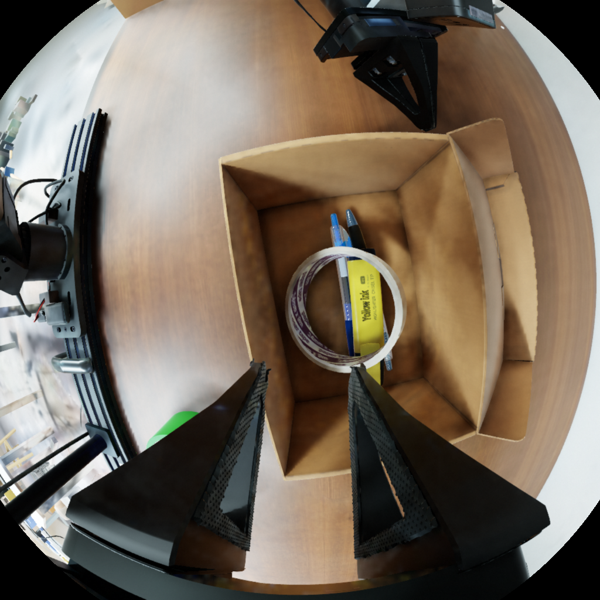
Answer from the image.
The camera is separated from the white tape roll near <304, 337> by 20 centimeters.
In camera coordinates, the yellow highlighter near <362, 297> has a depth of 19 centimeters.
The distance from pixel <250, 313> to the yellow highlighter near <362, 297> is 10 centimeters.
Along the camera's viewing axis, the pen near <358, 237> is 20 centimeters out.
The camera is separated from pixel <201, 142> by 21 centimeters.
